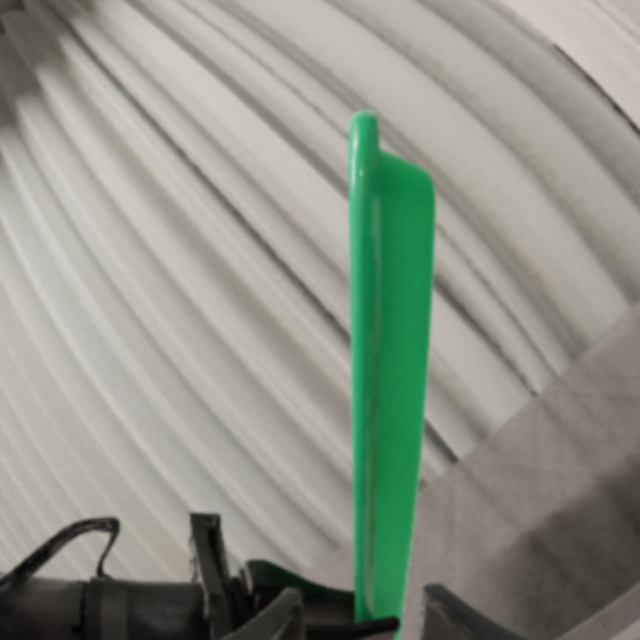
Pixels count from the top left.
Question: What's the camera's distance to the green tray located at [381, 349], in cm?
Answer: The distance between the lens and the green tray located at [381, 349] is 13.4 centimetres.

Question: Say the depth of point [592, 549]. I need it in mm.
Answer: Point [592, 549] sits 309 millimetres from the camera.

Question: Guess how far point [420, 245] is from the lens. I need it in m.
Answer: The estimated depth of point [420, 245] from the camera is 0.127 metres.

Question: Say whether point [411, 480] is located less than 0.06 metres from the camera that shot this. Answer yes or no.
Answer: No

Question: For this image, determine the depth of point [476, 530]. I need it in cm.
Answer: In this image, the depth of point [476, 530] is roughly 52.5 centimetres.

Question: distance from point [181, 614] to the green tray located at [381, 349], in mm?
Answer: A string stretched from point [181, 614] to the green tray located at [381, 349] would measure 129 millimetres.

